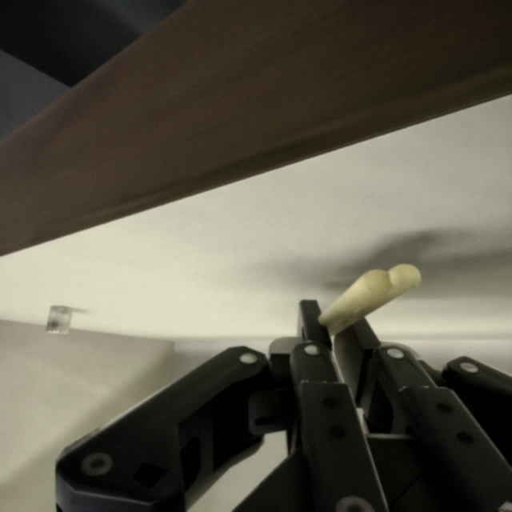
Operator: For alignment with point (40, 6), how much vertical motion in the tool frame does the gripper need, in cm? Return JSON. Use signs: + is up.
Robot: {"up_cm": 15.3}
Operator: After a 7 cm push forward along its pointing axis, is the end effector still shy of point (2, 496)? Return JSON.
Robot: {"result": true}
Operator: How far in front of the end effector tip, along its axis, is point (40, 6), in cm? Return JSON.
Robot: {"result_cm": 20.2}
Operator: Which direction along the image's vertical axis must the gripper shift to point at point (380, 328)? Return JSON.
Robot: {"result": "down"}
